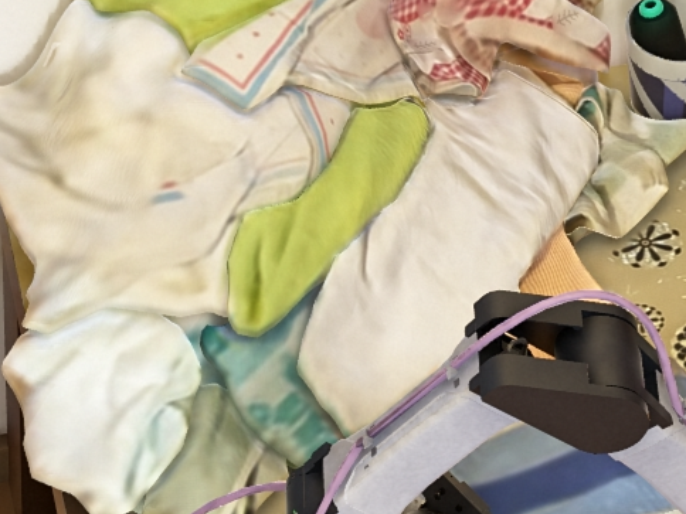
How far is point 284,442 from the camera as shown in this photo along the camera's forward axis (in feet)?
9.308

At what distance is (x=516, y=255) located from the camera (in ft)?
9.628

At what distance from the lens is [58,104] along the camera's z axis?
9.639ft

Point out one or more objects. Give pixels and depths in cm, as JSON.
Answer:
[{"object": "crumpled pale cloth", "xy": [141, 375], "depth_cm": 284.9}, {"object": "pale greenish cloth", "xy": [641, 153], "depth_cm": 305.9}, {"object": "large cream tea towel", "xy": [133, 136], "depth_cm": 285.6}, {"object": "red checked cloth", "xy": [471, 6], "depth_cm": 304.3}, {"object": "green towel", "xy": [347, 197], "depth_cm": 284.2}]

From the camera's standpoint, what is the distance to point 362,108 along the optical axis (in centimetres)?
291.8

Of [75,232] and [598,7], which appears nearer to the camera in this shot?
[75,232]

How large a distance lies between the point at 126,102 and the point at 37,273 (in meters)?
0.170

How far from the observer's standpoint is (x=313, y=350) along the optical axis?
9.254 feet

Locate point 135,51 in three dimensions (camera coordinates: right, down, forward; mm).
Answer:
(-174, -173, 2890)

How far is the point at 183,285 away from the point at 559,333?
0.444 m

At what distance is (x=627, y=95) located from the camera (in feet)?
10.382

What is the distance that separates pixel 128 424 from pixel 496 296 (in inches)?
18.68

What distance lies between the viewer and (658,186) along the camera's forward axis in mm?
3050

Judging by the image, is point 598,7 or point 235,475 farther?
point 598,7

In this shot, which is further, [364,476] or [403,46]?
[403,46]

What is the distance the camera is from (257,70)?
2.863m

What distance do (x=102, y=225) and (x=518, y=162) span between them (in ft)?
1.240

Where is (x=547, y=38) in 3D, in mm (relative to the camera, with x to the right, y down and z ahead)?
(183, -195, 3066)
